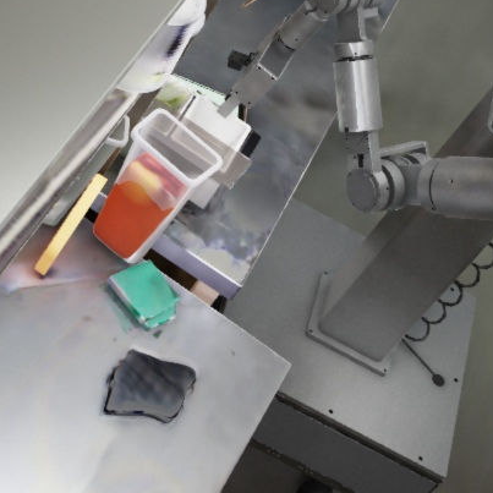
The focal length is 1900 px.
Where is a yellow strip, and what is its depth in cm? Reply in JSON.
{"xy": [43, 267], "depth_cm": 293.5}
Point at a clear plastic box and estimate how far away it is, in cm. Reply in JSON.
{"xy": [152, 165], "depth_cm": 291.9}
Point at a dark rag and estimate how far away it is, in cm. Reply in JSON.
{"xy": [144, 394], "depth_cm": 289.0}
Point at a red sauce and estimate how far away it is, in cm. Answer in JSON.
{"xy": [136, 223], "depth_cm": 299.6}
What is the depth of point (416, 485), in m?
3.693
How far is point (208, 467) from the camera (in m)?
2.873
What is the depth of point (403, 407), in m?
3.732
